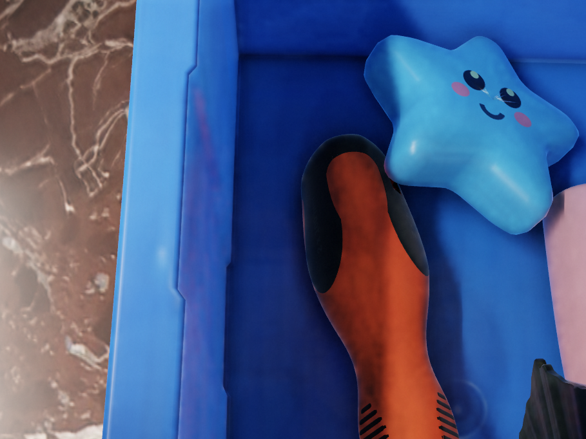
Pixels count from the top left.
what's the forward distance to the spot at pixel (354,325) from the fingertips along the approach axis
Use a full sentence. The gripper's remaining advance to be level with the spot at pixel (354,325) is 9.0 cm.
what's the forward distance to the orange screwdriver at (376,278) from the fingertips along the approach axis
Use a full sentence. The gripper's remaining advance to be level with the orange screwdriver at (376,278) is 9.3 cm.
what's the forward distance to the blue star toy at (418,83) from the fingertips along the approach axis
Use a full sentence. The gripper's remaining advance to be level with the blue star toy at (418,83) is 12.5 cm.
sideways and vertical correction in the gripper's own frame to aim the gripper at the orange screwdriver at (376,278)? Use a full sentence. To line the gripper up with the orange screwdriver at (376,278) in its own frame, it should move 3.0 cm right and 1.3 cm down.
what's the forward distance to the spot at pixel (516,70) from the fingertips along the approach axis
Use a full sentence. The gripper's remaining advance to be level with the spot at pixel (516,70) is 16.9 cm.
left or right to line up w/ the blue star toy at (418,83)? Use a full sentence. Compared with the jaws, the blue star toy at (418,83) is off to the right.
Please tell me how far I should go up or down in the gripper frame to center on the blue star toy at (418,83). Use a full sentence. The up/down offset of the blue star toy at (418,83) from the tool axis, in the gripper's frame, is 3.1 cm up.
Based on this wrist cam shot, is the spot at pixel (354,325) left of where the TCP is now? no
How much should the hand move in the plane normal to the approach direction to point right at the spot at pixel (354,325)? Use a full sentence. Aligning the claw with the spot at pixel (354,325) in the tool frame takes 2.5 cm right and 2.4 cm down.
